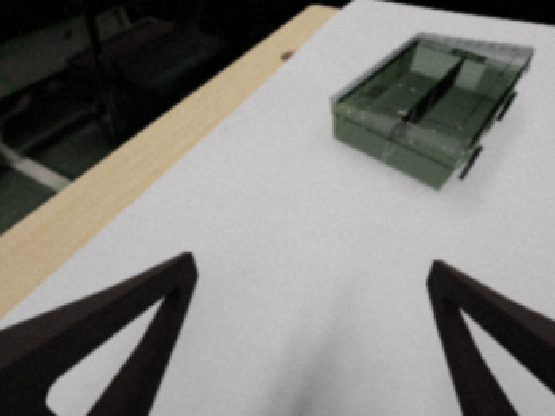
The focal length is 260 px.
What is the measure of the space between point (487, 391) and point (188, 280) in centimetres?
11.2

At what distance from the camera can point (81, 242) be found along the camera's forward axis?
0.881 ft

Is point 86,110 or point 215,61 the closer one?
point 215,61

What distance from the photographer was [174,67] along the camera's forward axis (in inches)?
35.24

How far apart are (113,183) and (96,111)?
1519 mm

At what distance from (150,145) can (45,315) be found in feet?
0.997

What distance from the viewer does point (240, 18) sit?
4.763ft

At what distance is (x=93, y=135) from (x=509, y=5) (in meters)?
1.867

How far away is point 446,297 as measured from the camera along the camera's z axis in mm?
89

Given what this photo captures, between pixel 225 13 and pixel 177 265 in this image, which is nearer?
pixel 177 265

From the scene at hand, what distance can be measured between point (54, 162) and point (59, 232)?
1309 mm

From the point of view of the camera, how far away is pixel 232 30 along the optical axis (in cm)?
141.0

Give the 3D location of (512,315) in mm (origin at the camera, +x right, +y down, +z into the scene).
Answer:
(61, 27, 58)

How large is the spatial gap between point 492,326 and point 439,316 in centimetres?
3.0

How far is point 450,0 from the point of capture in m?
0.940

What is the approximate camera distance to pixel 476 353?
0.080 meters

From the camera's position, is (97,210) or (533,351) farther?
(97,210)

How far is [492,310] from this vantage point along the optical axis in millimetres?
64

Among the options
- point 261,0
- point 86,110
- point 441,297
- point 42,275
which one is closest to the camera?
point 441,297

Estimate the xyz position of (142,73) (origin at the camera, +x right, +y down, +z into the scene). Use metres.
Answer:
(-0.388, -0.409, 0.881)

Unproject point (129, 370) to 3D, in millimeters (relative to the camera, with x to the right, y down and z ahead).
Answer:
(-45, 53, 94)

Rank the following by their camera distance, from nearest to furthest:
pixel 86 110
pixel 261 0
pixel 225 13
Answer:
pixel 261 0, pixel 225 13, pixel 86 110

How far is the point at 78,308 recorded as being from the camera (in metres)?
0.073
